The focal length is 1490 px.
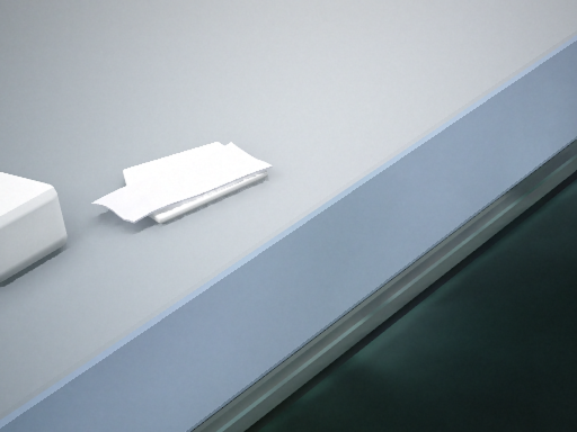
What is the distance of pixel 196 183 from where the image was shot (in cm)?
45.0

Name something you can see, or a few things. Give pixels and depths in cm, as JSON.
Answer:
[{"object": "white folded wipes", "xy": [198, 181], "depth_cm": 45.1}]

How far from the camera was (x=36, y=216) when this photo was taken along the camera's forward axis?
419 mm

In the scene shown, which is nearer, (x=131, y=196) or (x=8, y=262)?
(x=8, y=262)

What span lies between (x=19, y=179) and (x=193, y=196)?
0.167 feet

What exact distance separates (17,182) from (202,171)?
5.9 cm

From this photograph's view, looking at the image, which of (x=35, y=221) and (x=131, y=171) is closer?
(x=35, y=221)

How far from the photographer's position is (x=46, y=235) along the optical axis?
423 millimetres

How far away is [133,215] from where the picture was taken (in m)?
0.436

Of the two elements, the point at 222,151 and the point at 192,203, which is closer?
the point at 192,203

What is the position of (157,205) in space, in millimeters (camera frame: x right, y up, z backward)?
(-39, 3, -440)

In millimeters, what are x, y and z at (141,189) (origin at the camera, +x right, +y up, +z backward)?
(-44, 8, -446)

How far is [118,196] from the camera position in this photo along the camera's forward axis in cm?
44.4

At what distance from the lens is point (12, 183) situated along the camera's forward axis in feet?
1.400

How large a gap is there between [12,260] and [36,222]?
0.042ft

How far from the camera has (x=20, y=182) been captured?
0.427 meters

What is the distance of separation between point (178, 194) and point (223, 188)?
0.044ft

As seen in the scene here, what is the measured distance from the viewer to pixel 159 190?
0.447 metres
